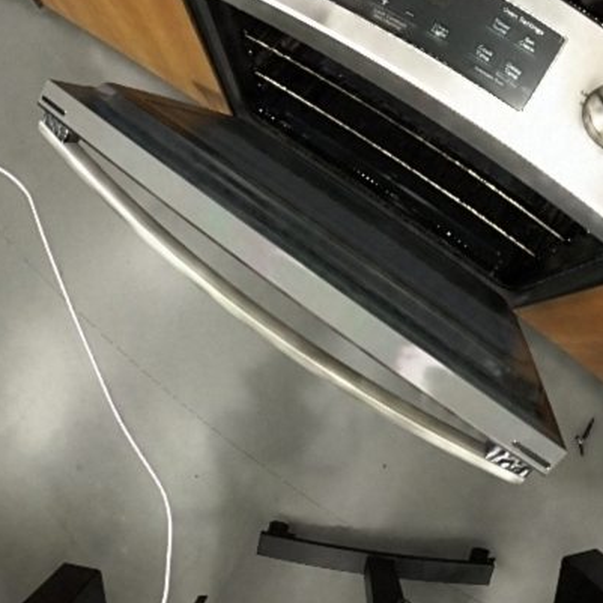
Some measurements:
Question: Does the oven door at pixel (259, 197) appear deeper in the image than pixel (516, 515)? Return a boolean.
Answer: false

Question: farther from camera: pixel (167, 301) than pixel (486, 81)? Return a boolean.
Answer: true

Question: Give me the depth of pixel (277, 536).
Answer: approximately 43.3 in

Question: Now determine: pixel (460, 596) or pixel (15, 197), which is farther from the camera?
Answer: pixel (15, 197)

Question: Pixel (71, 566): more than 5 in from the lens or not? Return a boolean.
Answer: false

